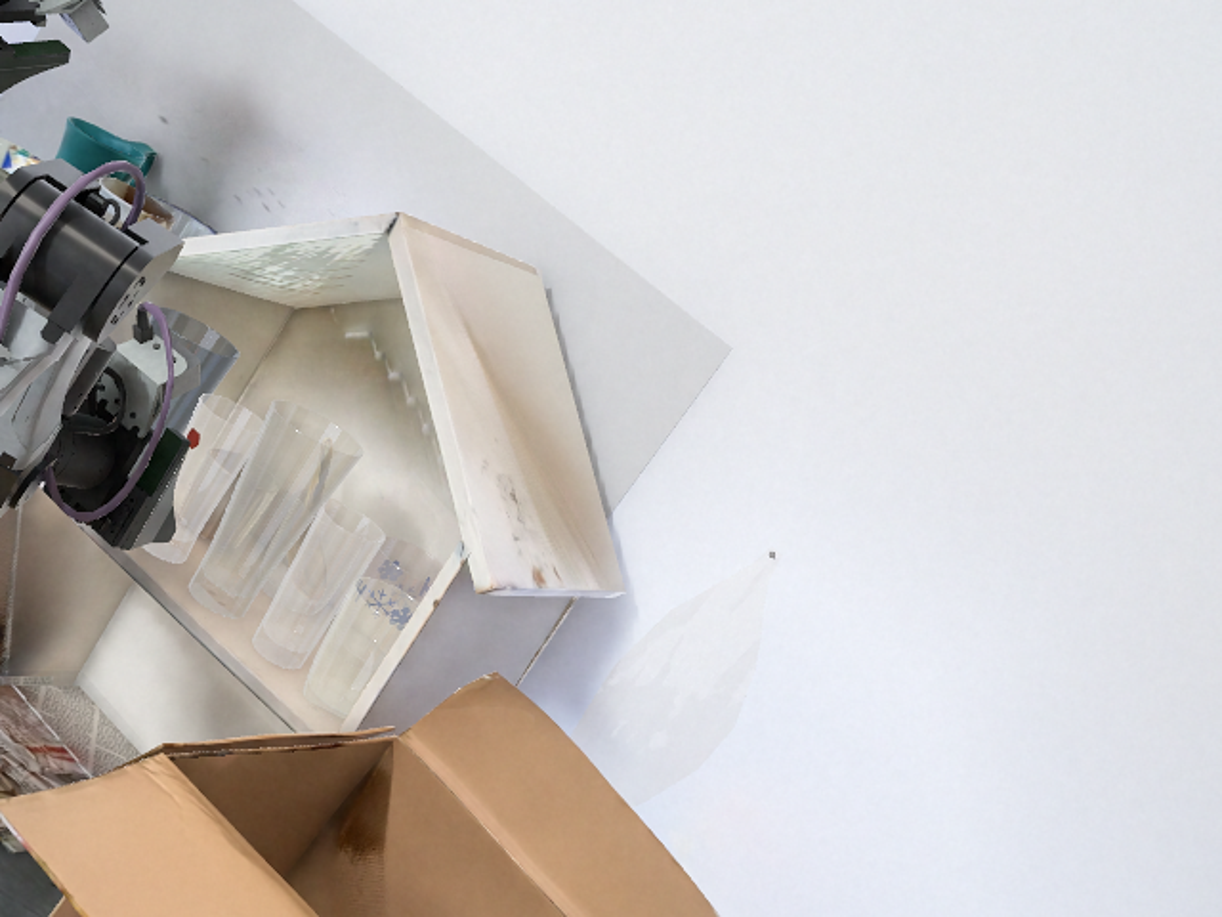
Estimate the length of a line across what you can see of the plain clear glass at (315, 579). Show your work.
True span ≈ 14.1 cm
Edges: (264, 657), (360, 512)
Apparent span = √((360 - 264)² + (657 - 512)²) = 174 px
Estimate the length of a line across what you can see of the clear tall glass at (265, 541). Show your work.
True span ≈ 18.6 cm
Edges: (231, 618), (322, 416)
Apparent span = √((322 - 231)² + (618 - 416)²) = 222 px
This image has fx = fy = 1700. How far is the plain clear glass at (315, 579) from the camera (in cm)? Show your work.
Distance from the camera = focal length · true span / apparent span = 1700 · 14.1 / 174 = 137.8 cm
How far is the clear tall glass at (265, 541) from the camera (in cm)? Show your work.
Distance from the camera = focal length · true span / apparent span = 1700 · 18.6 / 222 = 142.4 cm
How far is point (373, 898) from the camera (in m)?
1.269
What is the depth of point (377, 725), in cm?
132.2
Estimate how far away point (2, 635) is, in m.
1.590
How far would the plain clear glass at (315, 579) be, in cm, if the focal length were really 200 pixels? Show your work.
Distance from the camera = focal length · true span / apparent span = 200 · 14.1 / 174 = 16.2 cm
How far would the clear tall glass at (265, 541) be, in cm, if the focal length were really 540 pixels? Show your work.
Distance from the camera = focal length · true span / apparent span = 540 · 18.6 / 222 = 45.2 cm
